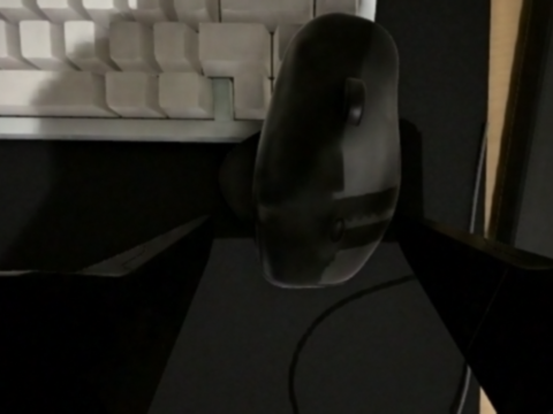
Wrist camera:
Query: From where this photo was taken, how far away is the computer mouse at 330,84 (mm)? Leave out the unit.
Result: 80
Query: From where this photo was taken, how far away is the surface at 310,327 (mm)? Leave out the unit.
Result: 146
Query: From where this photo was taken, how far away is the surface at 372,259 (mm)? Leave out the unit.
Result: 140
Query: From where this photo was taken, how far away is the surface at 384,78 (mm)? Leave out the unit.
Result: 84
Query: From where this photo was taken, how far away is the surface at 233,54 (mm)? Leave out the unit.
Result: 99
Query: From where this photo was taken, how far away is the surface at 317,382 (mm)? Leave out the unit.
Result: 149
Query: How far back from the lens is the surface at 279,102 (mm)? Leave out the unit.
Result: 83
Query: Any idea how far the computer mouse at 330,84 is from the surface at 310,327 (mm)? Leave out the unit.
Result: 136
